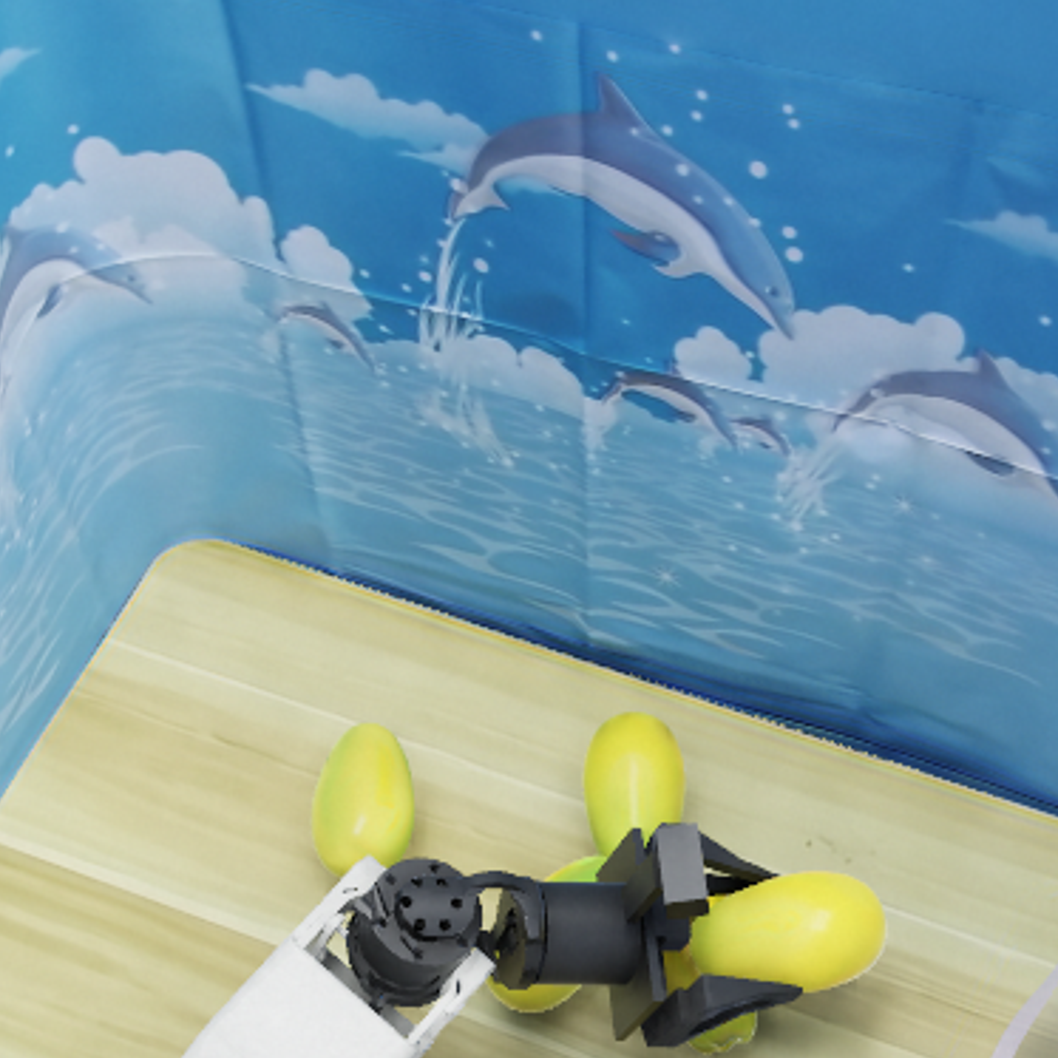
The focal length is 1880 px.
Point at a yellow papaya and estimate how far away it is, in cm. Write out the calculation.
Position in the image: (812, 909)
Endpoints: (788, 874), (788, 983)
Size in pixels = 983 - 874 = 109 px
Physical size ≈ 6.1 cm
Depth = focal length * physical size / size in pixels = 1880 * 6.1 / 109 = 105.2 cm
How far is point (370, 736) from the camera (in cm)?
124.9
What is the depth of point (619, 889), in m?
1.04
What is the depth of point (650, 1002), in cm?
100.3
